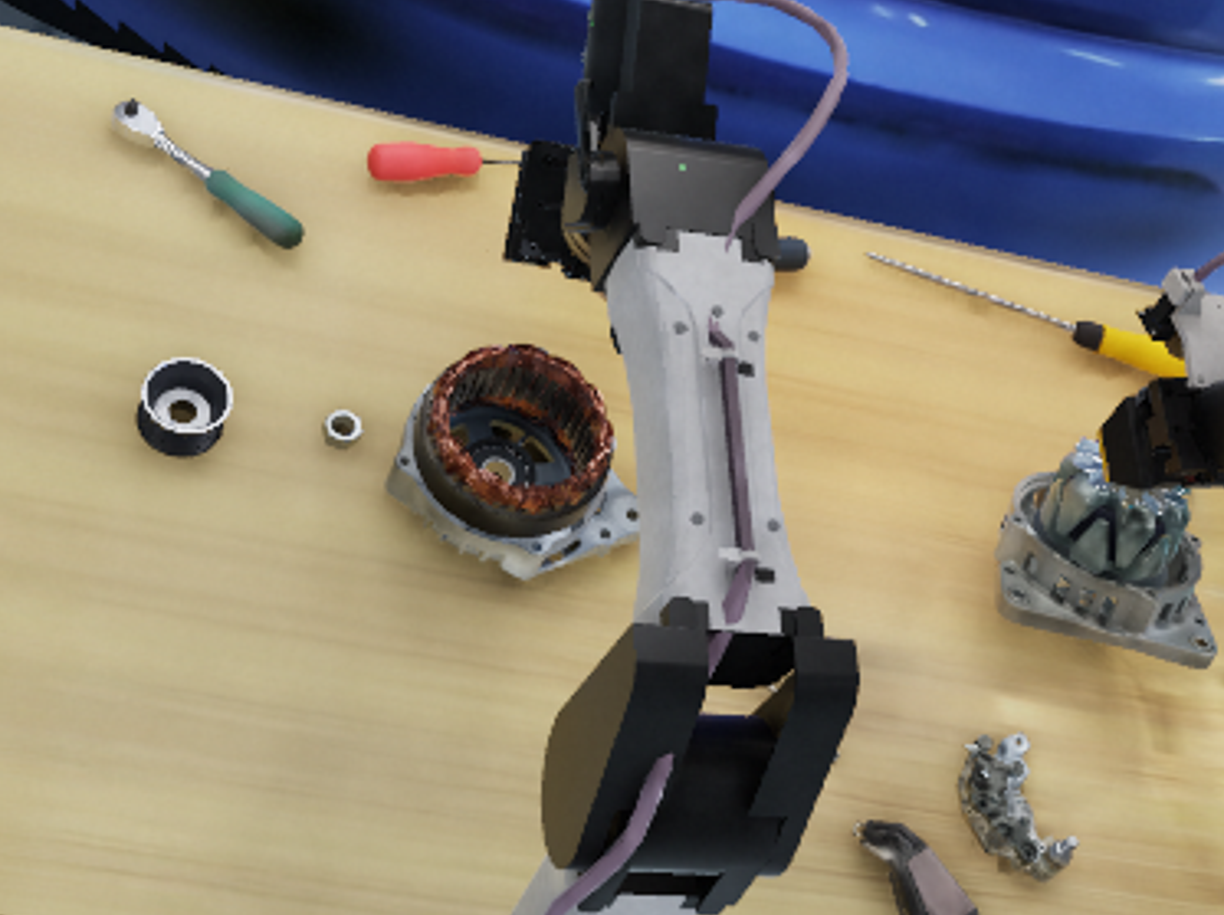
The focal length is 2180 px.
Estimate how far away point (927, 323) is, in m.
1.623
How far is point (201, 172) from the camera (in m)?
1.476
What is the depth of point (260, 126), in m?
1.539
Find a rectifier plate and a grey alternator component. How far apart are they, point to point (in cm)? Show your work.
Rectifier plate: at (1015, 828), depth ≈ 134.8 cm
Grey alternator component: at (1094, 559), depth ≈ 143.2 cm
Difference in the image plane ≈ 16.4 cm
Depth difference = 143.2 − 134.8 = 8.4 cm
Distance = √(difference in the image plane² + depth difference²) = √(16.4² + 8.4²) = 18.4 cm
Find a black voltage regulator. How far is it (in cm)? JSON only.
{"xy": [917, 903], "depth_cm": 129.2}
